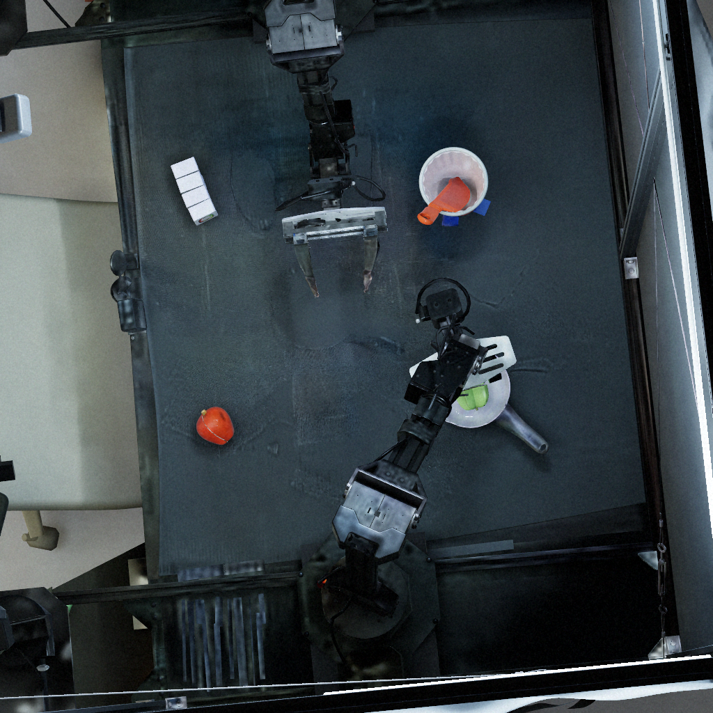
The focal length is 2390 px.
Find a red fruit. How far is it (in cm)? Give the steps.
Position in the image: (221, 428)
Edge pixels: (206, 409), (232, 435)
Size in the image = sqrt((232 - 206)^2 + (435 - 409)^2) = 37 px
Actual size: about 5.4 cm
Depth = focal length * actual size / size in the image = 2390 * 5.4 / 37 = 348.8 cm
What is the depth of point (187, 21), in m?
3.640
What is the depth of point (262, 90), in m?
3.637
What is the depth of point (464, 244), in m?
3.585
